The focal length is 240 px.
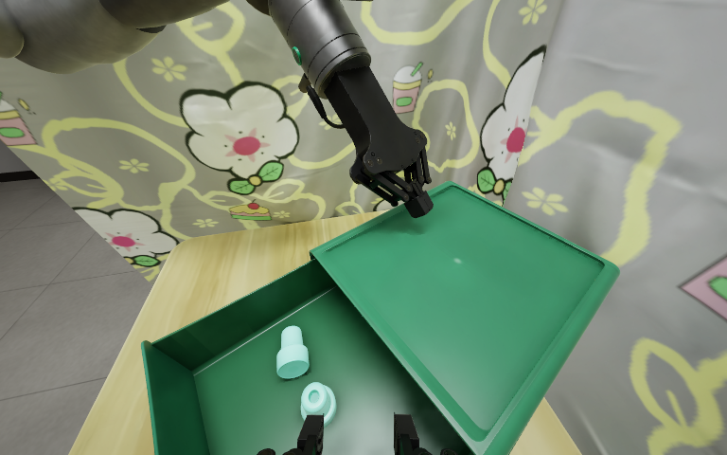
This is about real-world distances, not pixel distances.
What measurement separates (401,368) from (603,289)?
0.585 feet

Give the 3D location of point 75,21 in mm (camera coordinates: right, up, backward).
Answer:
(-281, 200, -233)

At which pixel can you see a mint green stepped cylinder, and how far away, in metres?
[296,363], 0.199 metres

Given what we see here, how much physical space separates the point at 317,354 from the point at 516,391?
159mm

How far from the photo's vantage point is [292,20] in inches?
7.48

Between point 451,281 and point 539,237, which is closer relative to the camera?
point 451,281

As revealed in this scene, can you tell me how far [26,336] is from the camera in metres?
1.134

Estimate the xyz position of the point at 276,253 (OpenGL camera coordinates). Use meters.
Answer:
(-0.192, -0.058, -0.530)

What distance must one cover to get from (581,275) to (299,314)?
26.7 cm

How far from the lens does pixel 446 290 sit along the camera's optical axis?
195mm

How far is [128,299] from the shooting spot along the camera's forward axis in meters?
1.278

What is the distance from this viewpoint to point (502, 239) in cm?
24.0

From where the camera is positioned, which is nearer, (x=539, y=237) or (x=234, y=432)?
(x=234, y=432)

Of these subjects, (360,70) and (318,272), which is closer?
(360,70)

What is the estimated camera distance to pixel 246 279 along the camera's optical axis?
0.480 meters

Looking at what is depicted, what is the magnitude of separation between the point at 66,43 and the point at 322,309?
39.3 cm

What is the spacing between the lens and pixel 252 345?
0.231 meters

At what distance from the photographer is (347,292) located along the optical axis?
190mm
